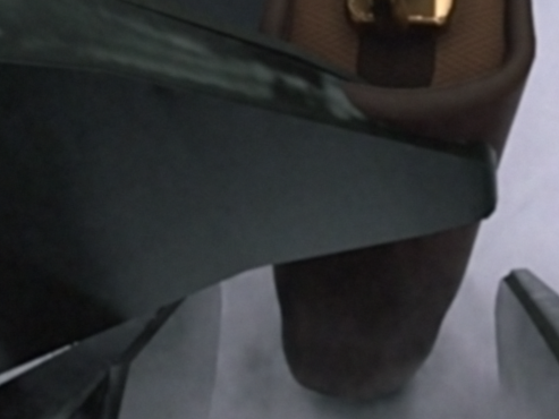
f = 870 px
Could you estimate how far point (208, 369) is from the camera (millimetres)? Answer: approximately 144 millimetres
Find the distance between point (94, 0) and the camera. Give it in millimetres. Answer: approximately 69 millimetres
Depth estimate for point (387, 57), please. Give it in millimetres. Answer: approximately 80 millimetres
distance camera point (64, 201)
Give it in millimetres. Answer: approximately 78 millimetres
